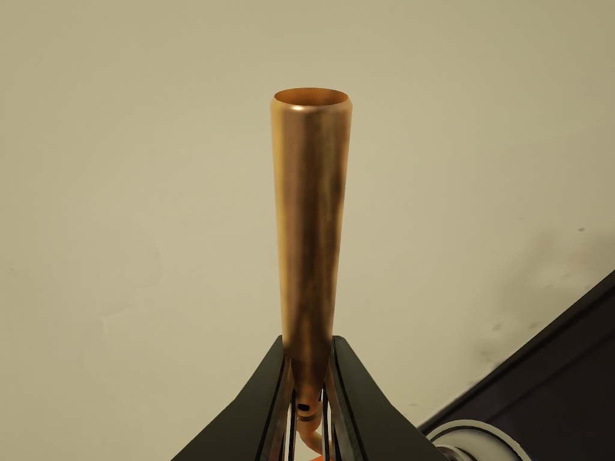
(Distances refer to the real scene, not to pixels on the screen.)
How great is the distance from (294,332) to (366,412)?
2.2 cm

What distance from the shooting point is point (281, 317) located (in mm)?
74

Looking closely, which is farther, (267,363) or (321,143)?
(267,363)

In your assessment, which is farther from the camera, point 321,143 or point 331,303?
point 331,303

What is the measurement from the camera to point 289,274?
6.2cm

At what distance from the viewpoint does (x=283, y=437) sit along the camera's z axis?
79 mm

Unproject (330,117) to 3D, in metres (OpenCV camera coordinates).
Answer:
(0.003, -0.015, 0.044)

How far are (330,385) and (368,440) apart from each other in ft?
0.08

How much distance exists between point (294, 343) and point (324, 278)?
0.02 meters

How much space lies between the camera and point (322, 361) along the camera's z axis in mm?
79

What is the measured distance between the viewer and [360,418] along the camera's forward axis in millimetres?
56

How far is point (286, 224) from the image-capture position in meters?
0.06

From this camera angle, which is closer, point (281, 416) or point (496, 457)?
point (281, 416)

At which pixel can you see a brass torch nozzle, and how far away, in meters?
[303, 274], 0.061 meters

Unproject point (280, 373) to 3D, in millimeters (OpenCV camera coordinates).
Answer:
(-6, 31, 71)

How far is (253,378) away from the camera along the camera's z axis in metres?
0.07

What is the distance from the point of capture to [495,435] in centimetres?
14.8
